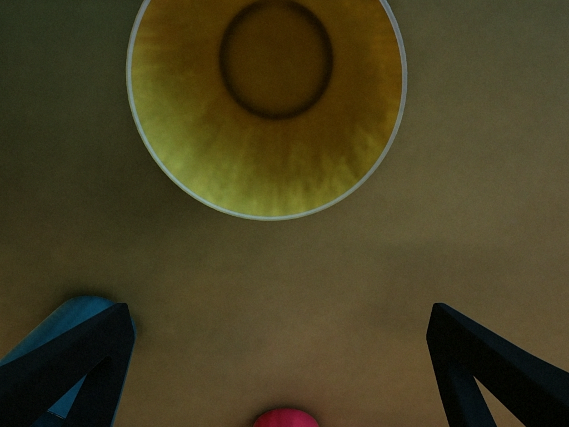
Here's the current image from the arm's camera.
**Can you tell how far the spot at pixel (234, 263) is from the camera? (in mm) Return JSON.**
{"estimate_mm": 238}

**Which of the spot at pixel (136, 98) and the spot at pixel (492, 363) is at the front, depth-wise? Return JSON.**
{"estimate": "spot at pixel (492, 363)"}

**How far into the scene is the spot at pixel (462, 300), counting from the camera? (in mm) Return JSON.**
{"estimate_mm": 250}

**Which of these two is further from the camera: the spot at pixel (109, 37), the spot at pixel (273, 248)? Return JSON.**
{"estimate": "spot at pixel (273, 248)"}

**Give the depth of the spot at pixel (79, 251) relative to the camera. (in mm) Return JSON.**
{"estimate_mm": 235}

